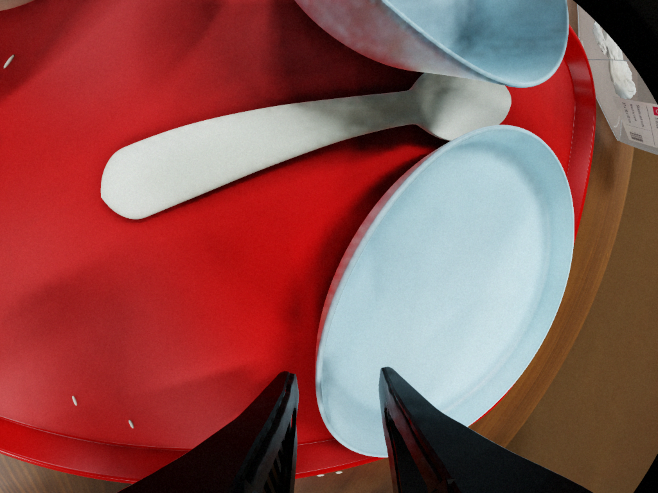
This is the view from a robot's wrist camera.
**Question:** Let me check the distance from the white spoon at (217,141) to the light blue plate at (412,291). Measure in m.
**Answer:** 0.099

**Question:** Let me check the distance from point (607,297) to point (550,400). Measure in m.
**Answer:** 0.169

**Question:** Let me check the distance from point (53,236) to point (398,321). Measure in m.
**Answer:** 0.142

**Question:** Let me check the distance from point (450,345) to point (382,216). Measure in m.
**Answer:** 0.108

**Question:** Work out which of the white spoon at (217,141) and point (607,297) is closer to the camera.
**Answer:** white spoon at (217,141)

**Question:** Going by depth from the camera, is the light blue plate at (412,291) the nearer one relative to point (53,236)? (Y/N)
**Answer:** N

